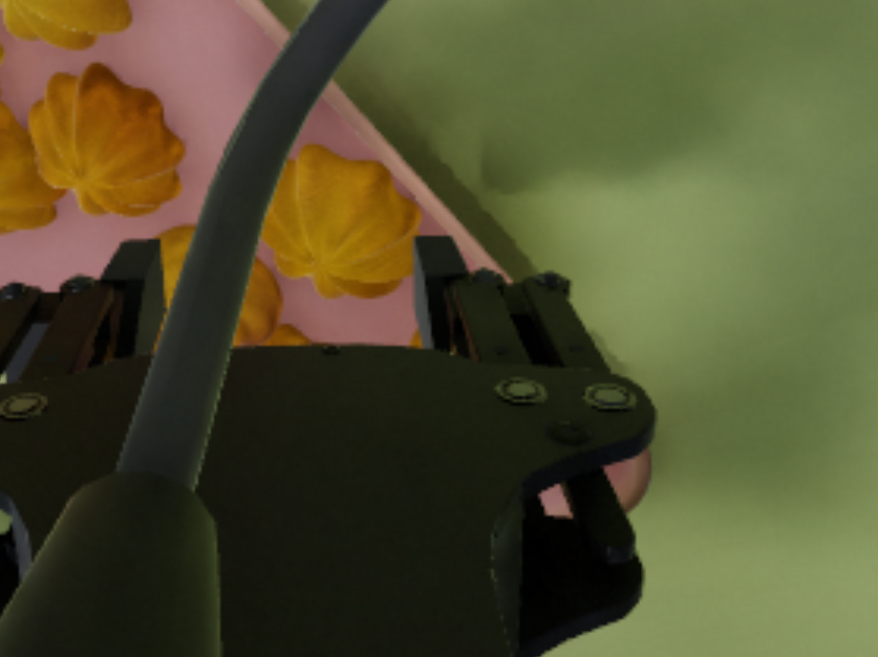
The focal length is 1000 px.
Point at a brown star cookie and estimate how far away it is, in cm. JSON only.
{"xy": [111, 174], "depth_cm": 23.9}
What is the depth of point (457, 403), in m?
0.12
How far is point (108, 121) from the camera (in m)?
0.24
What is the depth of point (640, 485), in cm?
24.4
